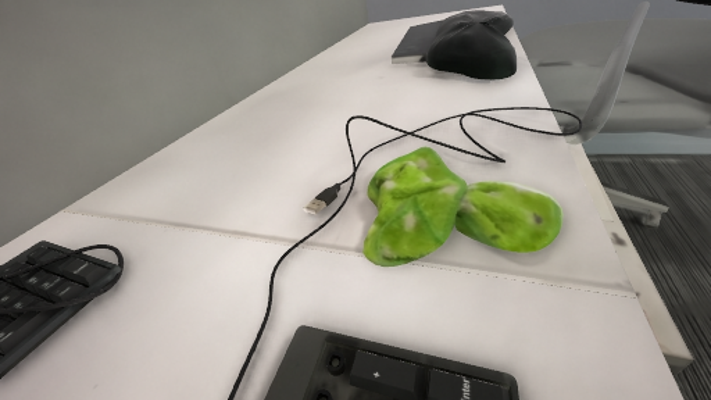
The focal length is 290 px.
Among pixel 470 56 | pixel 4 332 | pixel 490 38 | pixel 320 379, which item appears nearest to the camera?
pixel 320 379

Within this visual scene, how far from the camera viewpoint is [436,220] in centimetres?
24.2

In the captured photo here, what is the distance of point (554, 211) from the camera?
9.18 inches

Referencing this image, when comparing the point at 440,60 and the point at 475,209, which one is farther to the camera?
the point at 440,60

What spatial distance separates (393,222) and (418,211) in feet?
0.083

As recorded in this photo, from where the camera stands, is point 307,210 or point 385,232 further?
point 307,210

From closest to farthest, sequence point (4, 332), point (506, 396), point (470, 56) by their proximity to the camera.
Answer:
point (506, 396)
point (4, 332)
point (470, 56)

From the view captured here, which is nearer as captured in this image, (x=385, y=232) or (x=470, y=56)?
(x=385, y=232)

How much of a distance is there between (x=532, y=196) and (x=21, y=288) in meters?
0.464

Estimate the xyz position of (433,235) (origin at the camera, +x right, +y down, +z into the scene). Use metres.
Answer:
(0.064, 0.029, 0.235)

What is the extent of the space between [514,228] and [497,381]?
11.6cm

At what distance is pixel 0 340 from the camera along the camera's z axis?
0.689ft

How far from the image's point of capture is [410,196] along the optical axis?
0.869 feet

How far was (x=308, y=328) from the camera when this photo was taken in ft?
0.601

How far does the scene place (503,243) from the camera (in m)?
0.224

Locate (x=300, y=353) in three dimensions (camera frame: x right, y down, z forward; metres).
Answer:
(-0.033, 0.091, 0.171)

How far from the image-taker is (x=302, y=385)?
158 millimetres

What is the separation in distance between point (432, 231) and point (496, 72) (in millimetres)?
424

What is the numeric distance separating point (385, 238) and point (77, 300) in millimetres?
251

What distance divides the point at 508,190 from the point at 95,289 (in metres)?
0.370

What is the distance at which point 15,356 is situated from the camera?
0.685 feet

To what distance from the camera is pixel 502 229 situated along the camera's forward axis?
0.227m

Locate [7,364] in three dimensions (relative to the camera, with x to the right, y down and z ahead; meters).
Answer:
(-0.248, 0.117, 0.205)
